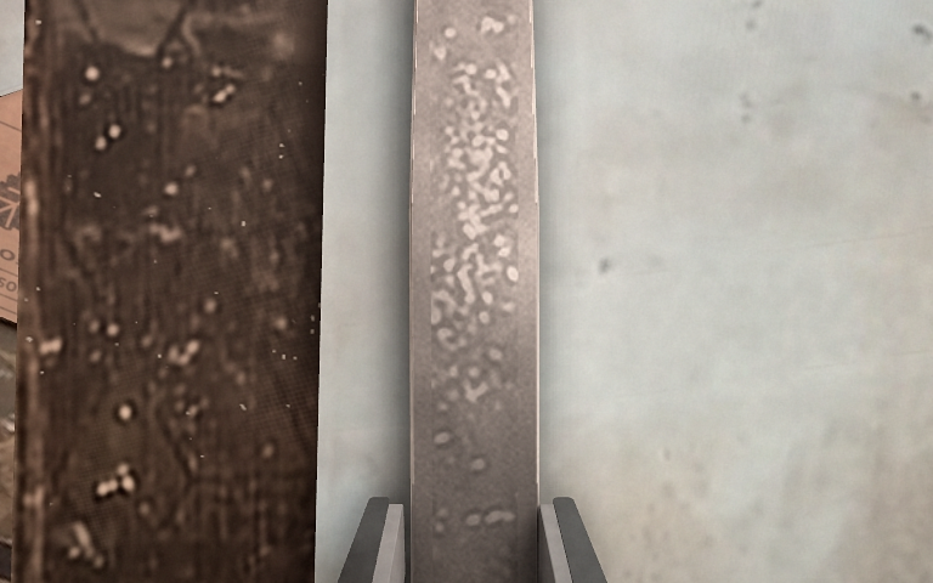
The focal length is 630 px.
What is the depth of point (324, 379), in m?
0.14
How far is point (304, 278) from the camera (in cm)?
15.7
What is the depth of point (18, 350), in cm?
15.4
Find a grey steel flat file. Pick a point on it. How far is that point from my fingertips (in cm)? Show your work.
Where the fingertips would meet: pixel (471, 538), depth ~ 13.5 cm
Grey steel flat file: pixel (492, 341), depth ~ 13.0 cm
Ahead = object depth - fingertip depth = 13.0 - 13.5 = -0.5 cm
Right of the fingertips ~ 0.4 cm
Down from the fingertips ~ -4.3 cm
Distance = sqrt(ahead**2 + right**2 + down**2) = sqrt((-0.5)**2 + 0.4**2 + (-4.3)**2) = 4.3 cm
